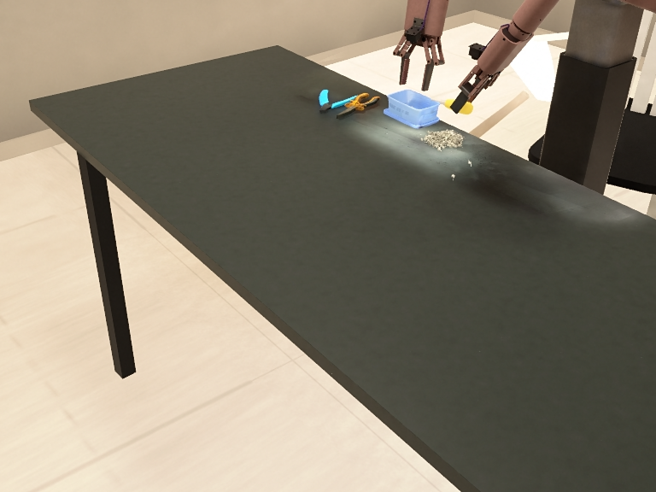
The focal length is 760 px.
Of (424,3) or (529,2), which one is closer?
(529,2)

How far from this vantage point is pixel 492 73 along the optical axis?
4.637ft

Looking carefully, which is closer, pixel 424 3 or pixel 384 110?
pixel 424 3

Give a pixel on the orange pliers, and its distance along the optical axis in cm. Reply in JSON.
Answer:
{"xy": [354, 103], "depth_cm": 172.7}

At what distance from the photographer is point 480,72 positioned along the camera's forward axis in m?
1.443

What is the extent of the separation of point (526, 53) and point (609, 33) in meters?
1.083

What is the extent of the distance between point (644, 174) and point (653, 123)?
1.398 ft

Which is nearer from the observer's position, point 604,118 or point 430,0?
point 430,0

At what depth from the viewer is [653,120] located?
2.671 m

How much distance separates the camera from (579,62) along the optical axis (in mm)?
1836

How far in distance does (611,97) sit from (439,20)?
54.5cm

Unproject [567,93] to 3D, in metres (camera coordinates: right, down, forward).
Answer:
(0.597, -0.380, 1.892)

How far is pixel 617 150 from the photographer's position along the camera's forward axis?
2.453 meters

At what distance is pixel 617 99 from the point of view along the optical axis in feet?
6.165

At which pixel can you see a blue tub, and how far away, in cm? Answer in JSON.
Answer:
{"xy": [426, 108], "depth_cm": 165.2}

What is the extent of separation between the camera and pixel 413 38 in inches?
62.51

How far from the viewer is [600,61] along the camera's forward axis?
180.2 cm

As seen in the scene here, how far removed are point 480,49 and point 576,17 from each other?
520 millimetres

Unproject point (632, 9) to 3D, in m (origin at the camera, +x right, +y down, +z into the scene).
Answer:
(0.706, -0.547, 1.760)
